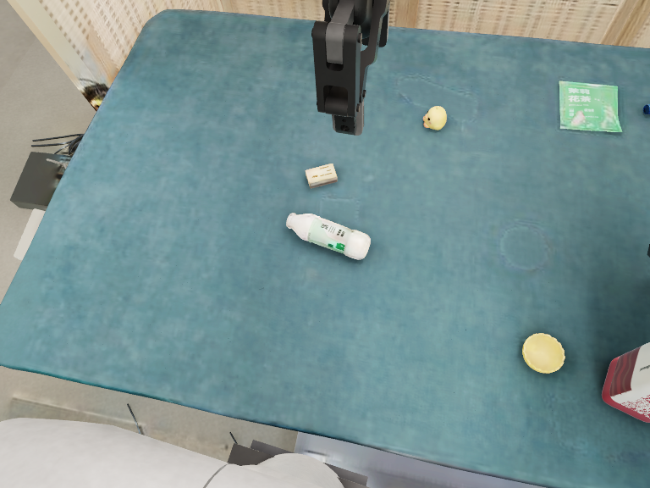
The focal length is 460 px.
Between the yellow round shell located at (548, 349) and the green square packet located at (583, 102), the greater distance from the camera belongs to the green square packet.
Of the small yellow toy located at (433, 121) and the point at (371, 313), the shallower in depth is the point at (371, 313).
Comparing how far the point at (267, 341) and the point at (637, 149) are from the camera, the farther is the point at (637, 149).
